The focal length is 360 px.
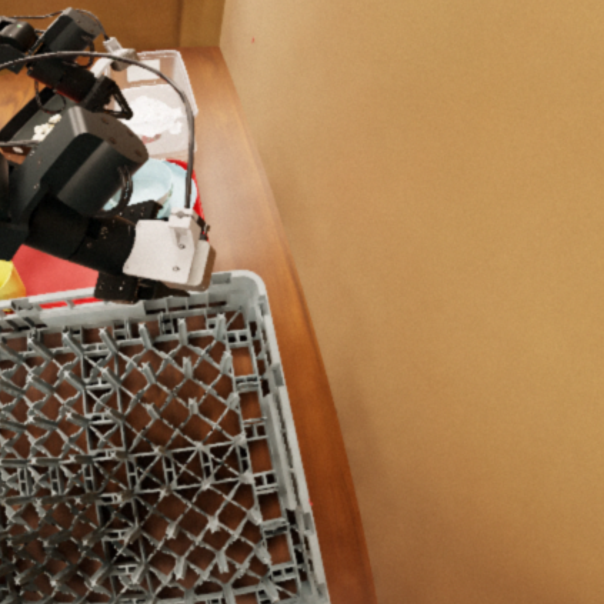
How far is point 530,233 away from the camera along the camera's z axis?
216 millimetres

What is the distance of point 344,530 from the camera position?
467 millimetres

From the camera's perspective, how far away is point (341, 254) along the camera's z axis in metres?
0.48

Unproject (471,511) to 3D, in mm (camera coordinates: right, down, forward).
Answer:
(167, 190, 275)

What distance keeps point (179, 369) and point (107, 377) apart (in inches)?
4.30

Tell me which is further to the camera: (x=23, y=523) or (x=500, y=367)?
(x=23, y=523)

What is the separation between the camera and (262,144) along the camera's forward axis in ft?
2.35

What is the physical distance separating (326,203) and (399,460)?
349 millimetres

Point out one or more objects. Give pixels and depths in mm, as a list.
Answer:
- grey dishwasher rack (243, 290): 520 mm

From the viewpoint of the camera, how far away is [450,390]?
1.016 ft

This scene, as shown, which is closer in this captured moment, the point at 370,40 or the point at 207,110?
the point at 370,40

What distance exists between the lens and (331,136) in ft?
1.47

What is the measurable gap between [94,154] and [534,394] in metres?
0.35

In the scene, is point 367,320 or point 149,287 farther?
point 367,320

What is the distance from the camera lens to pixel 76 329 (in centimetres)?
47.4

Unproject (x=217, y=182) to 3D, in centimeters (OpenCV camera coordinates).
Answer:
(-16.1, -24.0, 67.6)

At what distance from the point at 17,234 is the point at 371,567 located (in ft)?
2.00

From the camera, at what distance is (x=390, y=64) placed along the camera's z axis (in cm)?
30.9
